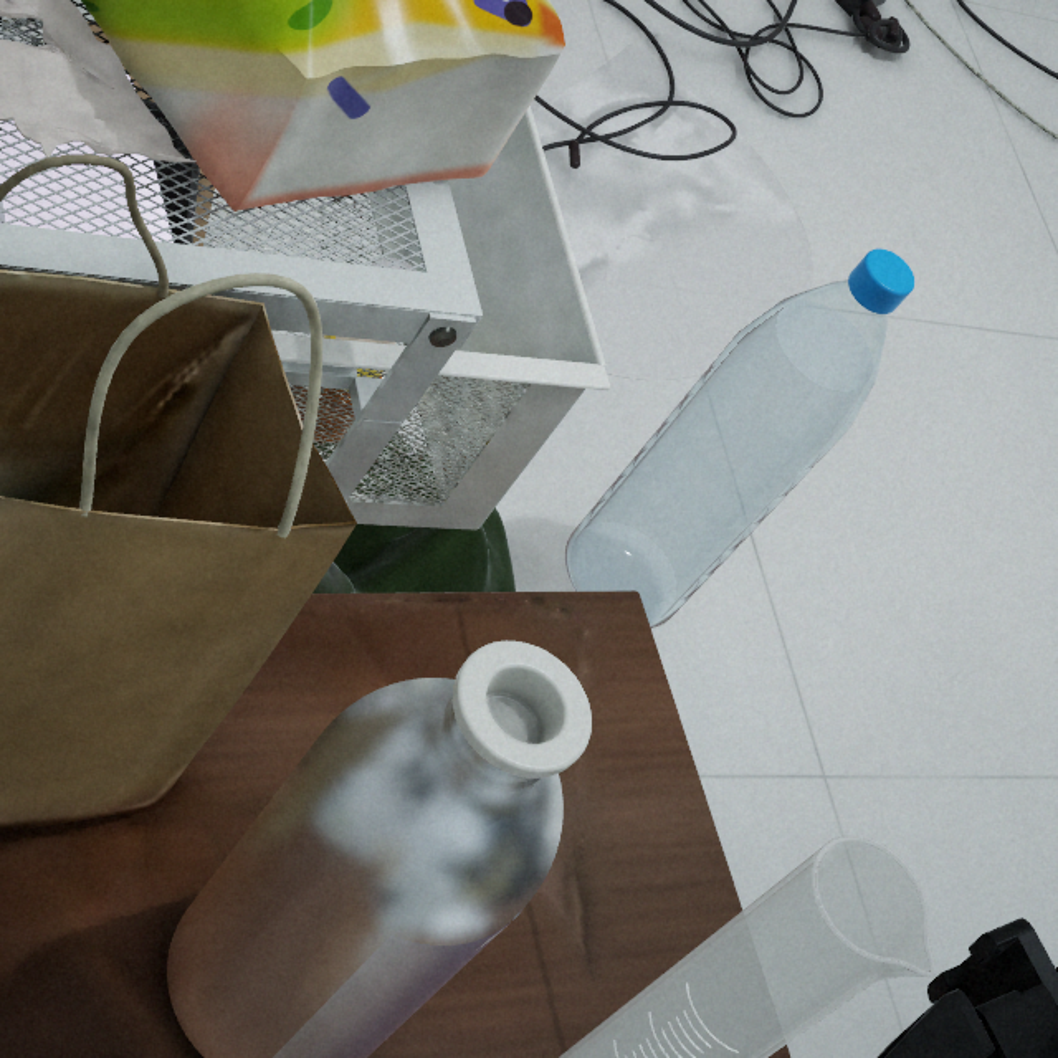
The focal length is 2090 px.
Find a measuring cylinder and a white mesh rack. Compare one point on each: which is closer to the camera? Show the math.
Measuring cylinder: at (777, 957), depth: about 48.0 cm
White mesh rack: at (467, 243), depth: about 84.0 cm
Comparison: 48.0 < 84.0
Closer to the camera: measuring cylinder
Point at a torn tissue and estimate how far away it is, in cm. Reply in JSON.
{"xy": [106, 104], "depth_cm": 62.6}
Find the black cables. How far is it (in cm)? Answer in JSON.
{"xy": [868, 22], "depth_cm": 185.6}
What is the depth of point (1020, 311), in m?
1.748
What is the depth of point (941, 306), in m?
1.704
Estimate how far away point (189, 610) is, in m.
0.580
